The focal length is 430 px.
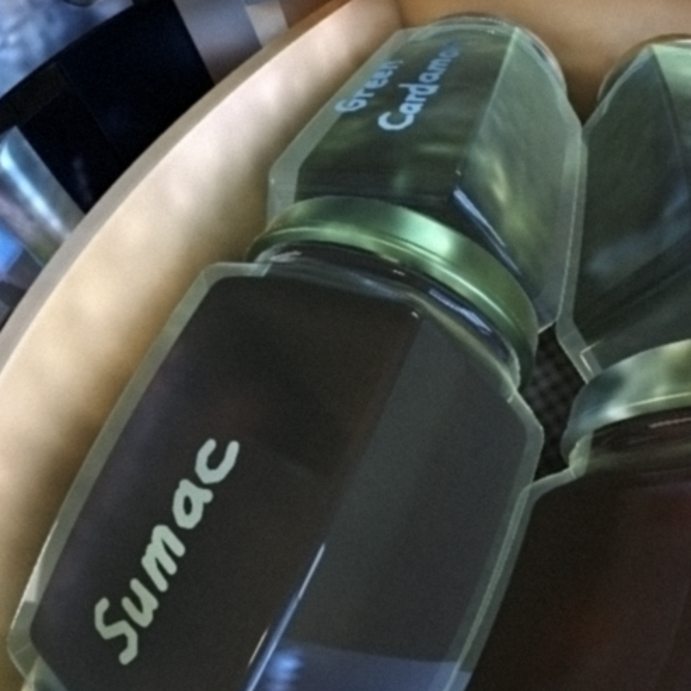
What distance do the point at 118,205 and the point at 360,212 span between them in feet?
0.16

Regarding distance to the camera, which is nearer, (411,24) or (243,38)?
(243,38)

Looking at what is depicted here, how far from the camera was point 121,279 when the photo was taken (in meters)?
0.08

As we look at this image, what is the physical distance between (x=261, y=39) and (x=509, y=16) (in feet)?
0.32

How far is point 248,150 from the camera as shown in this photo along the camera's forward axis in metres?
0.10

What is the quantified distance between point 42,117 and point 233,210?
0.08 m

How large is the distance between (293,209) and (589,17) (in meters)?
0.15

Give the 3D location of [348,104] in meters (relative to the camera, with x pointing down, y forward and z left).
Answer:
(-0.054, 0.084, 0.000)

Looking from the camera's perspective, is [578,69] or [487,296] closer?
[487,296]

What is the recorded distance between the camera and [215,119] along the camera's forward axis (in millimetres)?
87

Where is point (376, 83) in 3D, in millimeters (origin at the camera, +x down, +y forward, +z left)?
(-61, 87, -7)

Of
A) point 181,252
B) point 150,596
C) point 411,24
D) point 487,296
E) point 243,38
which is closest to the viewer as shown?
point 150,596

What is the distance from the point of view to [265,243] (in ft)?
0.25

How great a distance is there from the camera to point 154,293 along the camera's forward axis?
8.7cm

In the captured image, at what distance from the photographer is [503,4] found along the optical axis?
121mm

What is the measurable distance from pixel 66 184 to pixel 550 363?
15.9cm

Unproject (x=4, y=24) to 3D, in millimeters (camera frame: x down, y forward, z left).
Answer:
(-89, 70, 103)

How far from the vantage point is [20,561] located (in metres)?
0.06

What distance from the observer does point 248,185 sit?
103mm

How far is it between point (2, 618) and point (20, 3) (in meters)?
0.16

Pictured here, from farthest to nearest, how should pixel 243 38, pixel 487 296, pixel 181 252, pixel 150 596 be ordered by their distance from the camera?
pixel 243 38, pixel 181 252, pixel 487 296, pixel 150 596

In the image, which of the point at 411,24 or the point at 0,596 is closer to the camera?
the point at 0,596

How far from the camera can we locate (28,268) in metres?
0.16
